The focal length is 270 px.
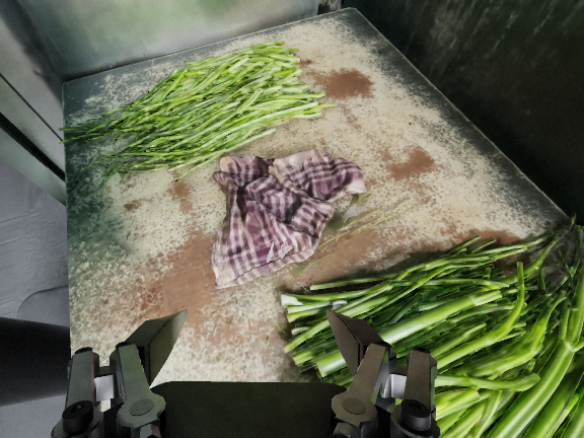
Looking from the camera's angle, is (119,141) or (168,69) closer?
(119,141)

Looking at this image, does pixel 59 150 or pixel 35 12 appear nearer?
pixel 35 12

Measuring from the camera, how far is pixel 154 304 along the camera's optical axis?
315mm

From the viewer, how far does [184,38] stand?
1.743 feet

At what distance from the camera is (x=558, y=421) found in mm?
260

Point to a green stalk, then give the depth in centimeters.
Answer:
(553, 377), 26.4 centimeters

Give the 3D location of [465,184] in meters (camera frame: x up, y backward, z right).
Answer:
(0.050, -0.418, 0.242)

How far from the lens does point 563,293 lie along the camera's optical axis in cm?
34.9

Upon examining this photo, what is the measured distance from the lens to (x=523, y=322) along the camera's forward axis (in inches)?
11.46

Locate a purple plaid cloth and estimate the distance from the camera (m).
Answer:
[293,214], 0.377 m

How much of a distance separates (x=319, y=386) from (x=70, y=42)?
2.167 ft

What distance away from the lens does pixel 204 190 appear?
392mm

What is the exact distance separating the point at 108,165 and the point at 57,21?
271 mm

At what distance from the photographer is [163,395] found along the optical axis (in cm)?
7.5

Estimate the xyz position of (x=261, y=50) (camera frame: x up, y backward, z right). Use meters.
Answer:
(0.301, -0.480, -0.060)

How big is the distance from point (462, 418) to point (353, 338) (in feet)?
0.68

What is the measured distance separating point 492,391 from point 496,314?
0.08m

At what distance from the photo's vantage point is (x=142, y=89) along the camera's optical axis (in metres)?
0.49

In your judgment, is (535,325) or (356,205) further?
(356,205)
